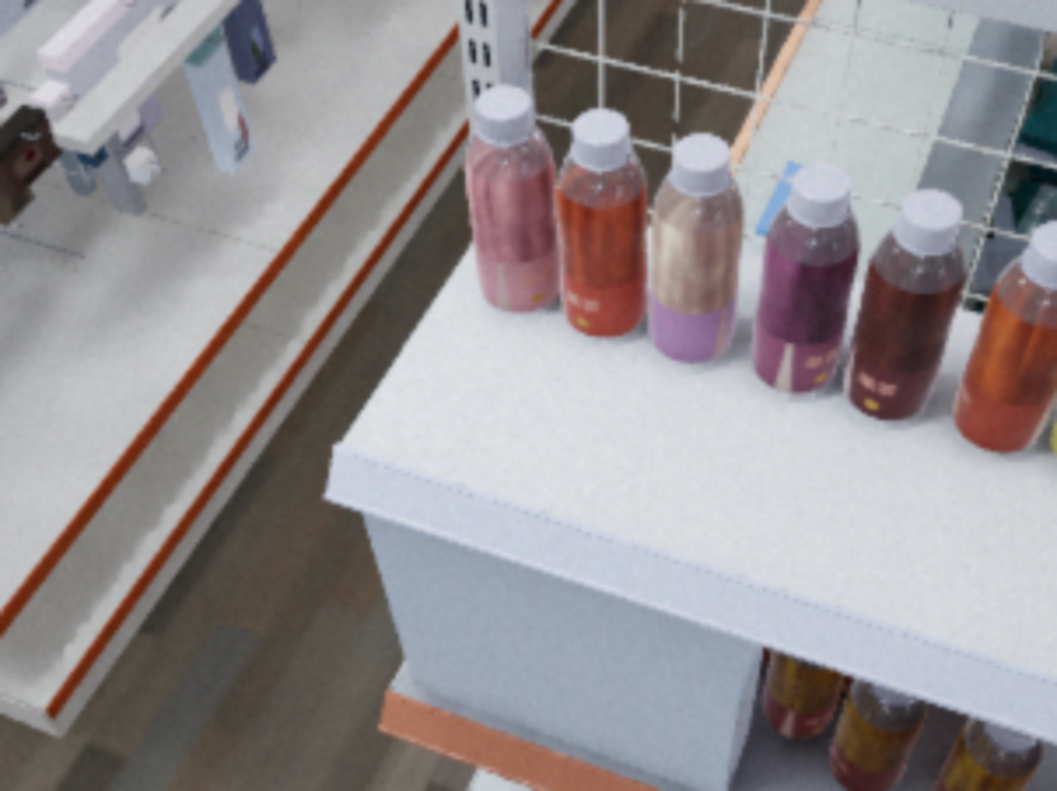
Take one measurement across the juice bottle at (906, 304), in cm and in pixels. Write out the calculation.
Physical size ≈ 6.1 cm
Opposite edges: (861, 293), (954, 316)
Size in the image = sqrt((954 - 861)^2 + (316 - 293)^2) = 96 px
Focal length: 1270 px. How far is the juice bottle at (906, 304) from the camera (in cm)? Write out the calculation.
Depth = focal length * physical size / size in the image = 1270 * 6.1 / 96 = 80.7 cm
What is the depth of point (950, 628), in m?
0.810
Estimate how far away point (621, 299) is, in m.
0.920
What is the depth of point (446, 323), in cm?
96.7
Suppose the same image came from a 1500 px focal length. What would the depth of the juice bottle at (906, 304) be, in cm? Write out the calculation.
Depth = focal length * physical size / size in the image = 1500 * 6.1 / 96 = 95.3 cm
